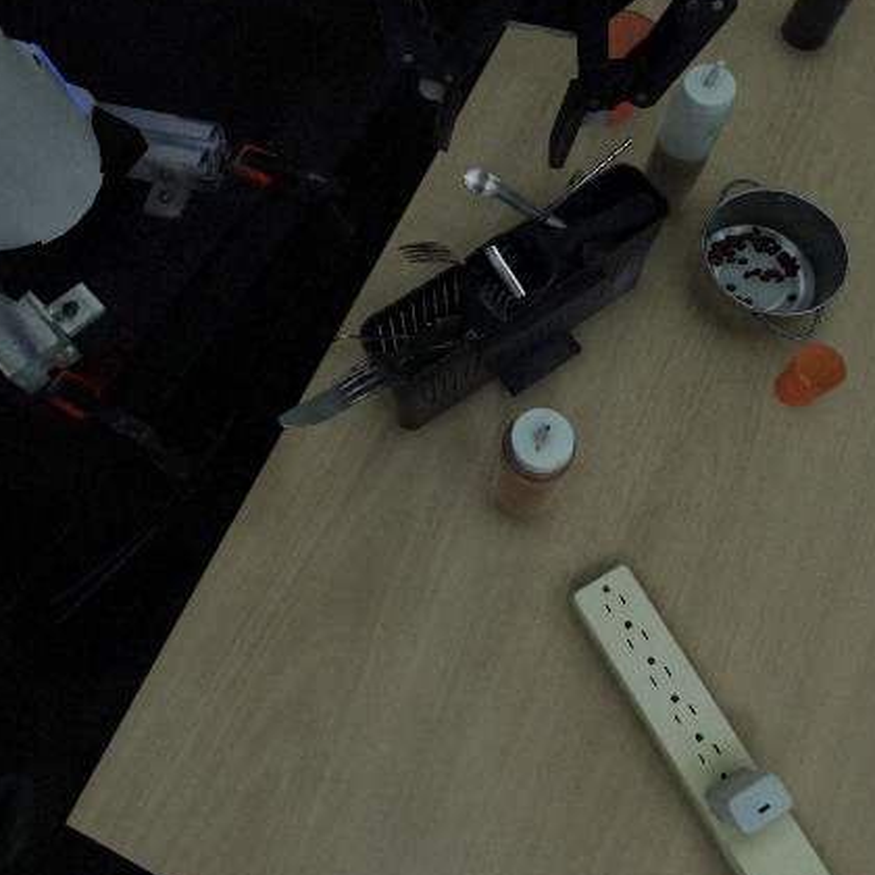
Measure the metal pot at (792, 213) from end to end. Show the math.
Actual size ~ 12.8 cm
Endpoints: (702, 236), (841, 289)
Size in pixels = sqrt((841 - 702)**2 + (289 - 236)**2) = 149 px
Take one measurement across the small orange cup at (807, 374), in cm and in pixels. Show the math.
Actual size ~ 5.8 cm
Endpoints: (775, 392), (840, 356)
Size in pixels = sqrt((840 - 775)**2 + (392 - 356)**2) = 74 px
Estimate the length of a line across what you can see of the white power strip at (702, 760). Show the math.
Actual size ~ 5.1 cm
Endpoints: (675, 778), (737, 739)
Size in pixels = sqrt((737 - 675)**2 + (778 - 739)**2) = 73 px
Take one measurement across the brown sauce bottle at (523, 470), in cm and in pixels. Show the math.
Actual size ~ 4.3 cm
Endpoints: (498, 462), (560, 483)
Size in pixels = sqrt((560 - 498)**2 + (483 - 462)**2) = 65 px
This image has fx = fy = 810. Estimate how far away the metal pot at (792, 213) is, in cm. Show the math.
Depth = focal length * actual size / size in pixels = 810 * 12.8 / 149 = 69.6 cm
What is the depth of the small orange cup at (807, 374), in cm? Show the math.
Depth = focal length * actual size / size in pixels = 810 * 5.8 / 74 = 63.5 cm
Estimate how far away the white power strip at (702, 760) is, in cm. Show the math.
Depth = focal length * actual size / size in pixels = 810 * 5.1 / 73 = 56.6 cm
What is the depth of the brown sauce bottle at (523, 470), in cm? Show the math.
Depth = focal length * actual size / size in pixels = 810 * 4.3 / 65 = 53.6 cm
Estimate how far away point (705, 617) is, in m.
0.620
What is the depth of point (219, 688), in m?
0.604
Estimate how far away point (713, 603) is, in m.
0.624
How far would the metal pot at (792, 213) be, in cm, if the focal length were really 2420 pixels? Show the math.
Depth = focal length * actual size / size in pixels = 2420 * 12.8 / 149 = 207.9 cm
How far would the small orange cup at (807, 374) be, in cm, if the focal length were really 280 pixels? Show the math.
Depth = focal length * actual size / size in pixels = 280 * 5.8 / 74 = 21.9 cm
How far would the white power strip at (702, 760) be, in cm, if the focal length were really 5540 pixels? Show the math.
Depth = focal length * actual size / size in pixels = 5540 * 5.1 / 73 = 387.0 cm
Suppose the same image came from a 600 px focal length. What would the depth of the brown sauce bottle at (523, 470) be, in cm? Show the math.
Depth = focal length * actual size / size in pixels = 600 * 4.3 / 65 = 39.7 cm
